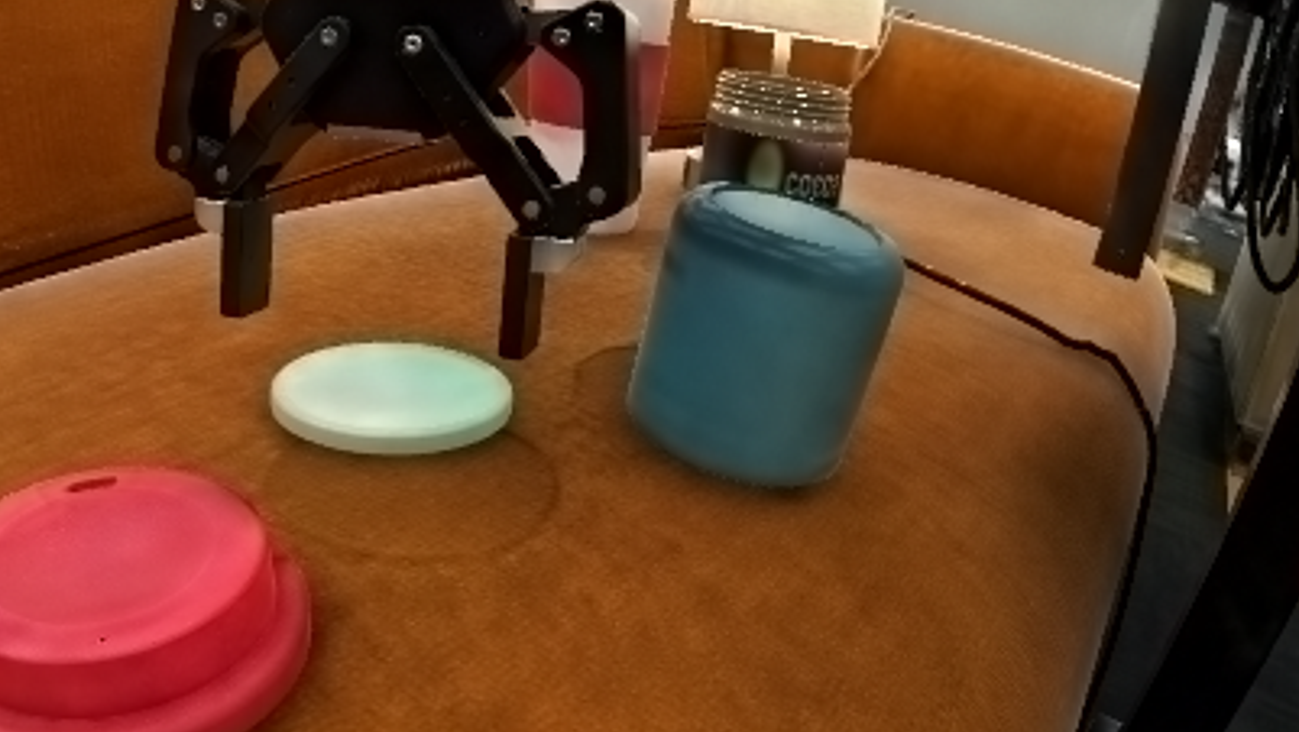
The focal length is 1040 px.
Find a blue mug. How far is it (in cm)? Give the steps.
Pixel: (727, 396)
Opposite edges: (648, 308), (874, 364)
Size in pixels = sqrt((874 - 648)^2 + (364 - 308)^2) = 233 px
Actual size ≈ 7.9 cm
Depth = focal length * actual size / size in pixels = 1040 * 7.9 / 233 = 35.3 cm
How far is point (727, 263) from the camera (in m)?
0.318
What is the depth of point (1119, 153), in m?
0.951
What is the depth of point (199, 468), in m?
0.307
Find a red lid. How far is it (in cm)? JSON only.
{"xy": [170, 617], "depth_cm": 19.6}
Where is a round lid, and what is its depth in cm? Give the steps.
Pixel: (416, 403)
Opposite edges: (272, 398), (511, 398)
Size in pixels = 511 - 272 = 239 px
Actual size ≈ 8.2 cm
Depth = focal length * actual size / size in pixels = 1040 * 8.2 / 239 = 35.7 cm
